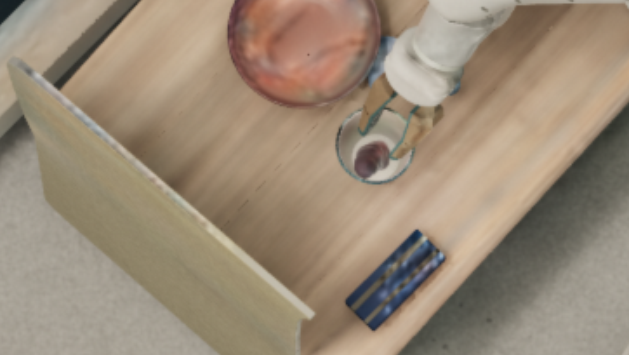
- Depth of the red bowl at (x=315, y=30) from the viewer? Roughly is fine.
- 461 cm.
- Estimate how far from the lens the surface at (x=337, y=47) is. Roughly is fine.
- 460 cm.
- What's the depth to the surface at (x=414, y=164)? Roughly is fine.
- 459 cm.
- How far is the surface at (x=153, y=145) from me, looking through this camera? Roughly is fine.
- 460 cm.
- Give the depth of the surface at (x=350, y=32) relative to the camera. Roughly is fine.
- 460 cm.
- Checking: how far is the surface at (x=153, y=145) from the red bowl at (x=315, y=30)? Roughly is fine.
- 27 cm.
